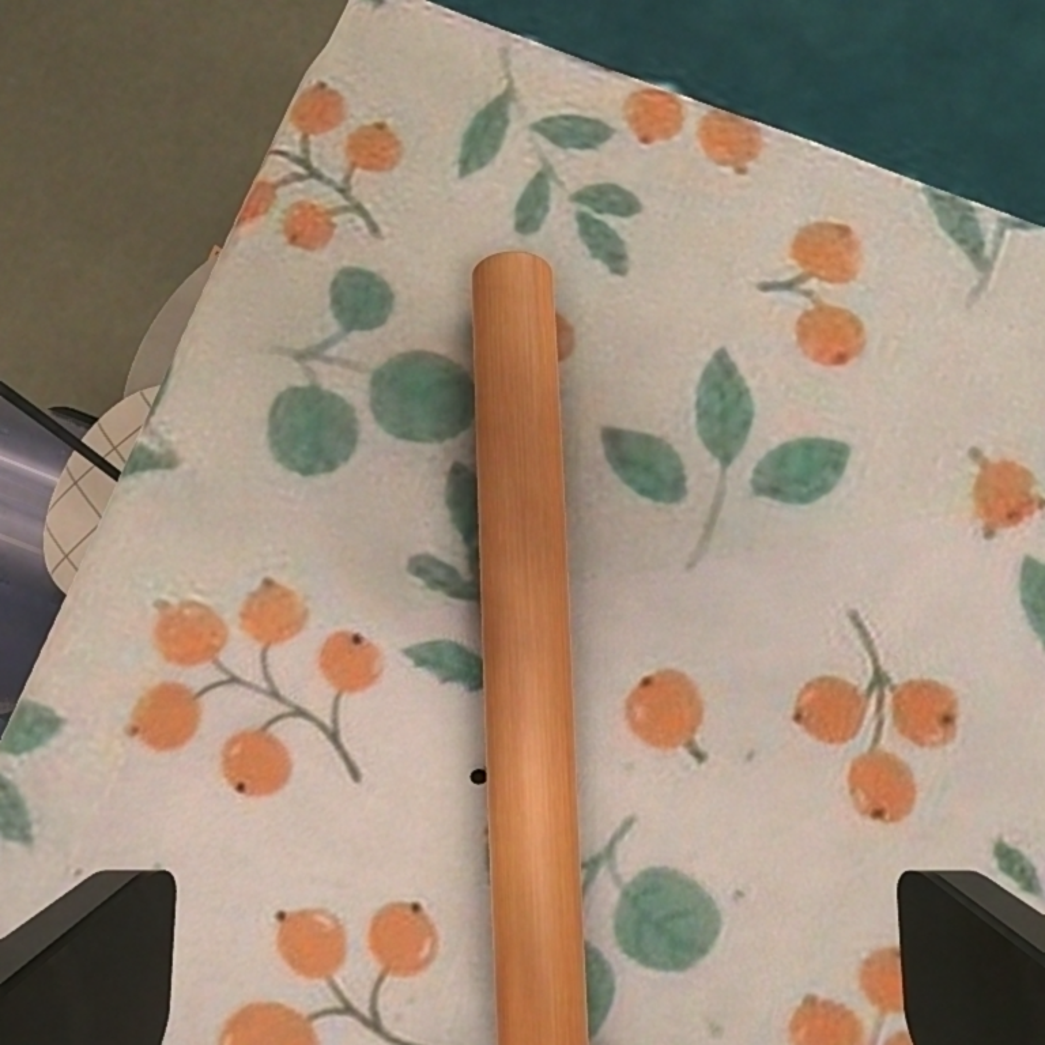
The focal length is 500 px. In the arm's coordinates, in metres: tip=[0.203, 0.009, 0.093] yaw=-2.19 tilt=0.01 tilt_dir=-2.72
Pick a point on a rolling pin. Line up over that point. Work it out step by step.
Rolling pin: pixel (509, 453)
Going straight down, the gripper lands at: (526, 733)
Gap right in the image ≈ -0.005 m
Gap up in the image ≈ 0.076 m
Image right, in the arm's axes = (cos(yaw), sin(yaw)) = (cos(-2.19), sin(-2.19)) = (-0.580, -0.814)
Image up, in the arm's axes = (-sin(yaw), cos(yaw)) = (0.814, -0.580)
Move = gap right × image right + gap up × image up = -0.005 × (-0.580, -0.814) + 0.076 × (0.814, -0.580) = (0.065, -0.040) m
Target = tip + move = (0.203, 0.009) + (0.065, -0.040) = (0.268, -0.031) m
Distance to move = √(0.065² + (-0.040)²) = 0.076 m
Lined up already (within 0.02 m)? 0.076 ≥ 0.02, so no
